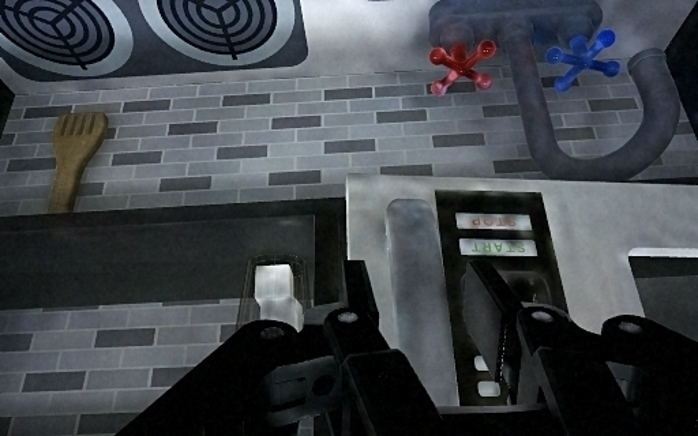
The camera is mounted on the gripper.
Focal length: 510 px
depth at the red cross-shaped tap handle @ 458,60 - 376 mm
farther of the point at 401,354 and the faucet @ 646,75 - the faucet @ 646,75
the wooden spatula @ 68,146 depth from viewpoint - 430 mm
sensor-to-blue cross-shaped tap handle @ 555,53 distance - 364 mm
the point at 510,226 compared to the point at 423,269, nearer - the point at 423,269
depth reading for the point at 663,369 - 107 mm
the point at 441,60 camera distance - 362 mm
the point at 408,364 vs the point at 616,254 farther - the point at 616,254
